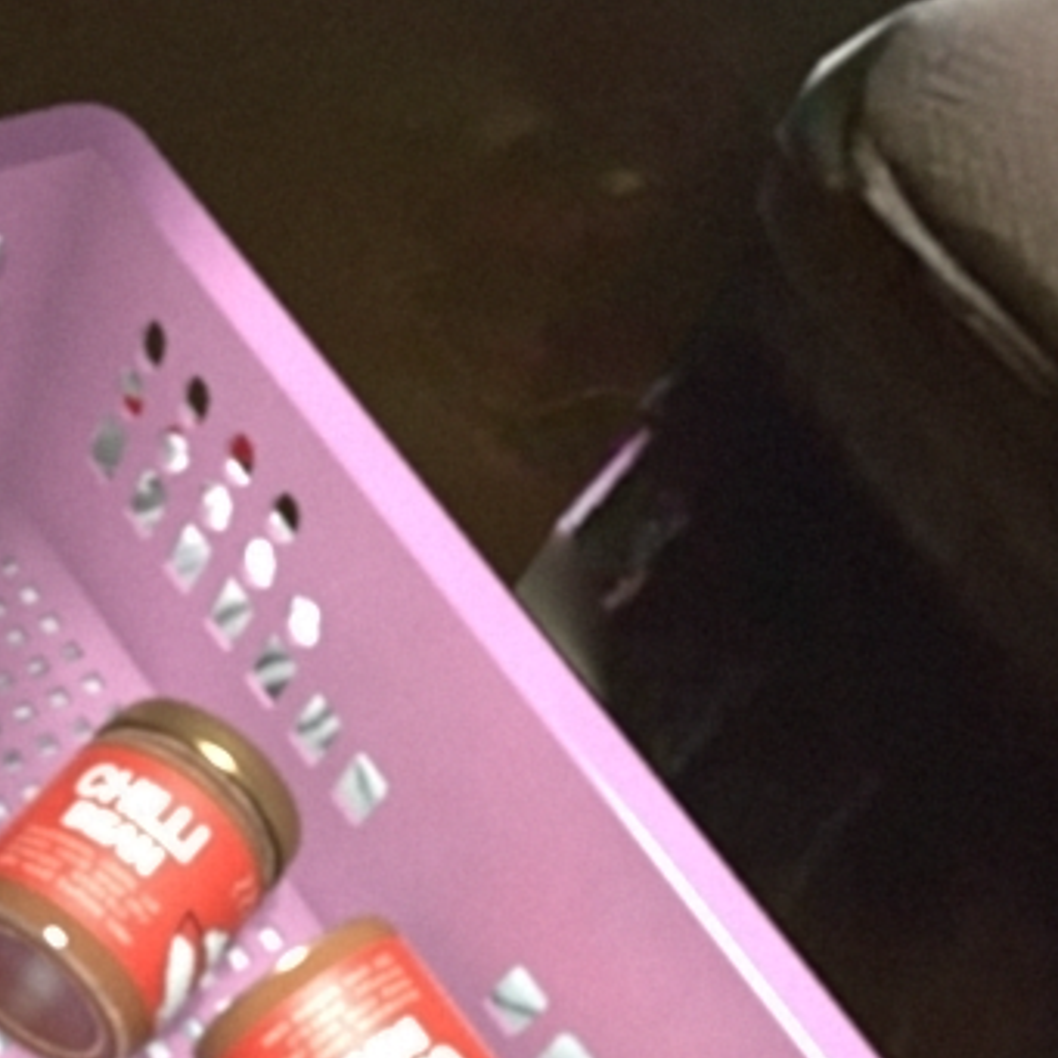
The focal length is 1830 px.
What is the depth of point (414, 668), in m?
0.35
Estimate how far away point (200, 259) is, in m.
0.36
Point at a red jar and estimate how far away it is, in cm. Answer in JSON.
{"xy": [172, 845], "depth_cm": 34.5}
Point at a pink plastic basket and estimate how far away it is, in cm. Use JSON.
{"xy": [488, 761], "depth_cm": 34.5}
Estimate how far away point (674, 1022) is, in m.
0.33
